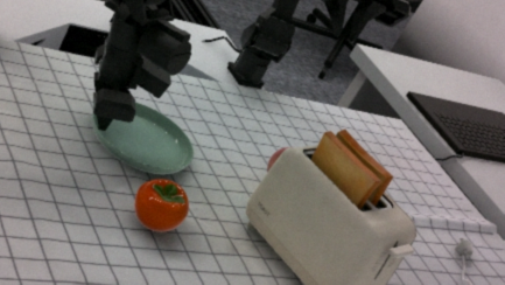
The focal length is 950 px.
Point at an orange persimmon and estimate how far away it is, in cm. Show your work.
Pixel: (161, 202)
Endpoints: (134, 205), (188, 205)
Apparent span = 188 − 134 = 54 px
Real span ≈ 8.0 cm
Distance = focal length × real span / apparent span = 950 × 8.0 / 54 = 140.7 cm
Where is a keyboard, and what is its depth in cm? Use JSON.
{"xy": [489, 141], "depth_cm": 221.4}
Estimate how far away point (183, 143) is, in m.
1.626
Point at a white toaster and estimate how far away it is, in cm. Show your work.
Pixel: (381, 231)
Endpoints: (267, 172), (391, 277)
Apparent span = √((391 − 267)² + (277 − 172)²) = 162 px
Real span ≈ 24.6 cm
Distance = focal length × real span / apparent span = 950 × 24.6 / 162 = 144.3 cm
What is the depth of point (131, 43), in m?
1.450
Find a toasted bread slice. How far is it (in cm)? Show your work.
Pixel: (337, 154)
Endpoints: (318, 143), (369, 195)
Apparent span = √((369 − 318)² + (195 − 143)²) = 73 px
Real span ≈ 11.2 cm
Distance = focal length × real span / apparent span = 950 × 11.2 / 73 = 145.8 cm
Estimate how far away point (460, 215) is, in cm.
192.2
